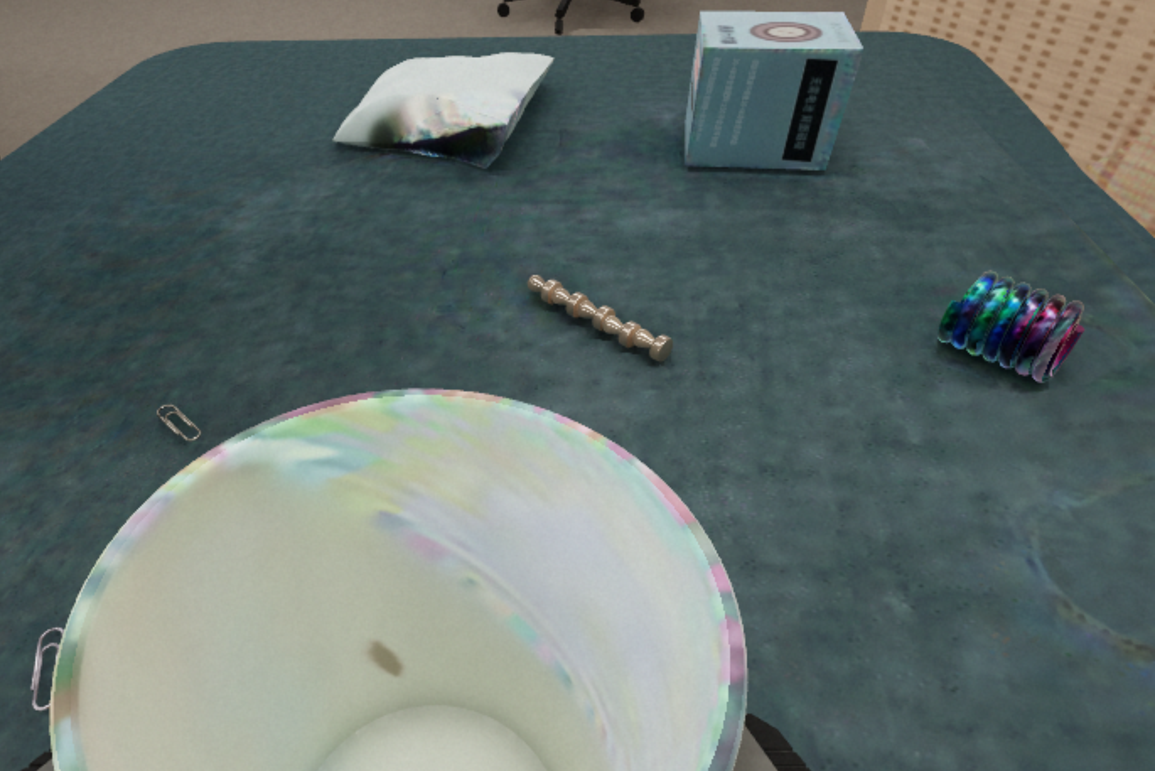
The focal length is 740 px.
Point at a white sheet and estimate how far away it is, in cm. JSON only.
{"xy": [499, 91], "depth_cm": 48.1}
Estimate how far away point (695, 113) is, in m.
0.442
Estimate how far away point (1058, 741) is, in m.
0.204
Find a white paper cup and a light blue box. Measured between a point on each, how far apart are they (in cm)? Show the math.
White paper cup: at (299, 758), depth: about 14.3 cm
Light blue box: at (783, 59), depth: about 41.5 cm
Offset in the image plane: about 33.7 cm
Depth offset = 41.5 - 14.3 = 27.2 cm
Total distance = sqrt(offset in the image plane^2 + depth offset^2) = sqrt(33.7^2 + 27.2^2) = 43.3 cm
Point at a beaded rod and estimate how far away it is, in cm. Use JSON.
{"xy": [577, 307], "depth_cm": 34.8}
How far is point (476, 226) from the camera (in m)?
0.422
